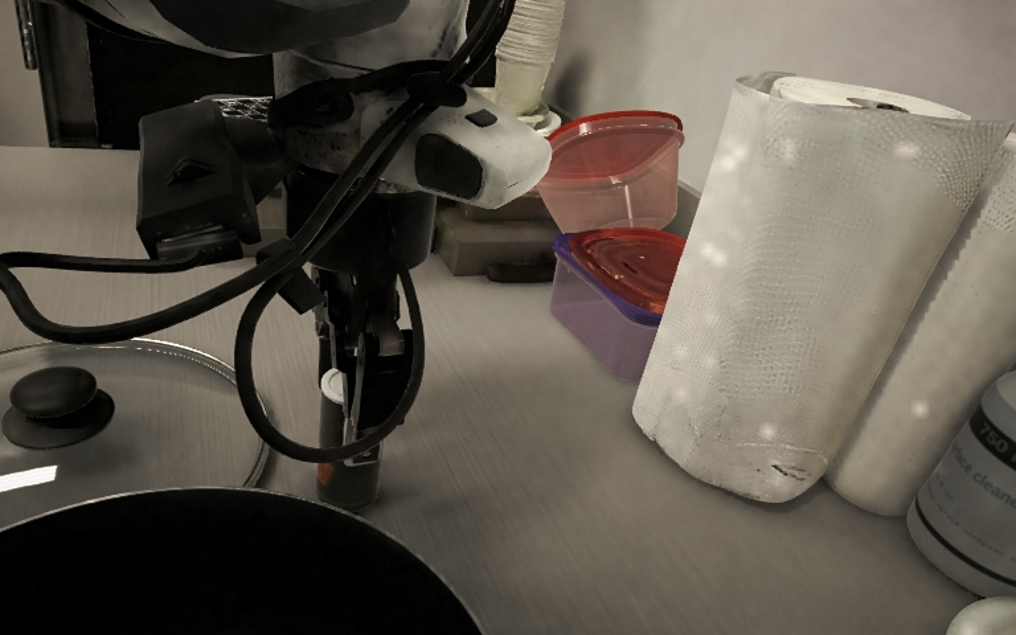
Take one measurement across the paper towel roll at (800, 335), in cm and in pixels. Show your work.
Actual size ≈ 31.0 cm
Endpoints: (750, 498), (878, 90)
Size in the image = √((878 - 750)² + (498 - 90)²) = 428 px
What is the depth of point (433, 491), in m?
0.454
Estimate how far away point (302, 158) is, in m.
0.294
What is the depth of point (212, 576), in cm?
31.7
